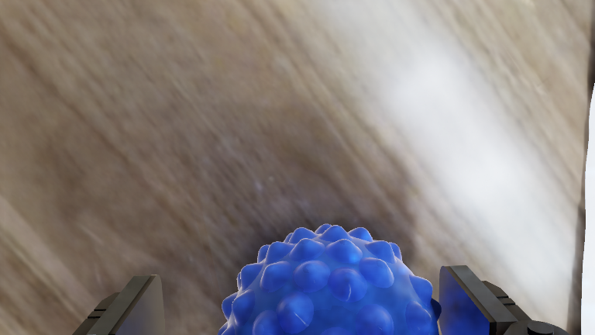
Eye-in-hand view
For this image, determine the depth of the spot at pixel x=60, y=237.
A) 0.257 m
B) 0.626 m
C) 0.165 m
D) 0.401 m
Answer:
C
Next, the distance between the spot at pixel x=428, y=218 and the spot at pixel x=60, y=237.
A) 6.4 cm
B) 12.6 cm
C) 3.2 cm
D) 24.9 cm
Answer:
B
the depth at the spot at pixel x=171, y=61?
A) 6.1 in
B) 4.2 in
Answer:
A
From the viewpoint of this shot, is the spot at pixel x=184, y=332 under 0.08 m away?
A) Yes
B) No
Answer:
B
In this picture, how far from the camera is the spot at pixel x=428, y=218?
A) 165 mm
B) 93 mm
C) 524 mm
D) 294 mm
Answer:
A
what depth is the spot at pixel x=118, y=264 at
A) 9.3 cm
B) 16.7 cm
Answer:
B
